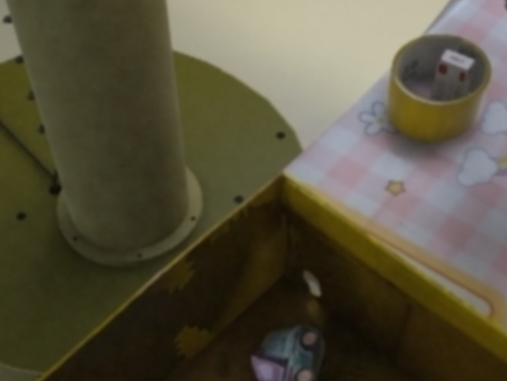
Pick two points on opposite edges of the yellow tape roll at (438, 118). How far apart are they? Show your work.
True span: about 9.6 cm
Edge pixels: (429, 140), (447, 34)
Span in pixels = sqrt((447 - 429)^2 + (140 - 34)^2) = 108 px
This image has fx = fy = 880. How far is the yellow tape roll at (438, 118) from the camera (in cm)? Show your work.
Distance = focal length * true span / span in pixels = 880 * 9.6 / 108 = 78.2 cm
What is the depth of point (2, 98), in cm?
127.3
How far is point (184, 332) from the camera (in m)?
0.60
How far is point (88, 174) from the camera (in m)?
1.00
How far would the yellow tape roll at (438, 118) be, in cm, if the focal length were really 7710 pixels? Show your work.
Distance = focal length * true span / span in pixels = 7710 * 9.6 / 108 = 685.3 cm
